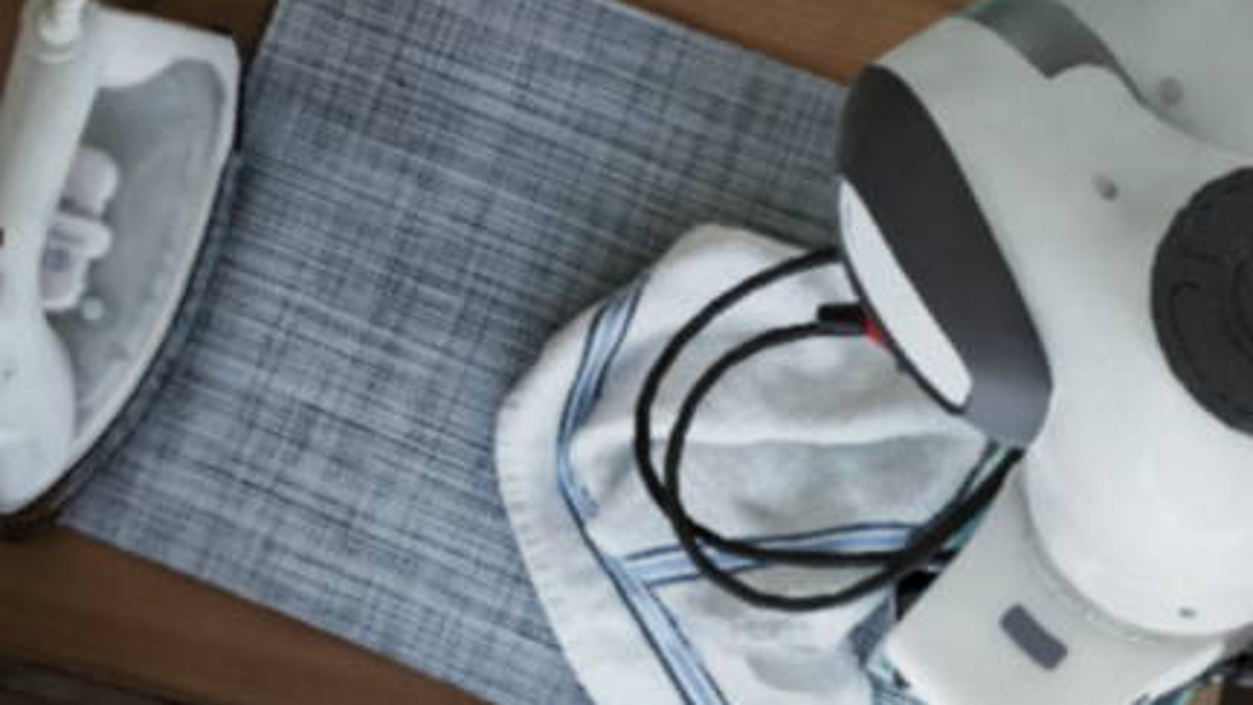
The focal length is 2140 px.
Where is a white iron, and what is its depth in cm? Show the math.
Position in the image: (42, 372)
Edges: (7, 527), (154, 17)
Apparent size = sqrt((154 - 7)^2 + (527 - 17)^2) = 531 px
Real size: about 24.4 cm
Distance from the camera = focal length * real size / apparent size = 2140 * 24.4 / 531 = 98.3 cm
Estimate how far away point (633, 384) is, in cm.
97.4
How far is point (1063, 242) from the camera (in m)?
0.522
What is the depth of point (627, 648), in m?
0.978
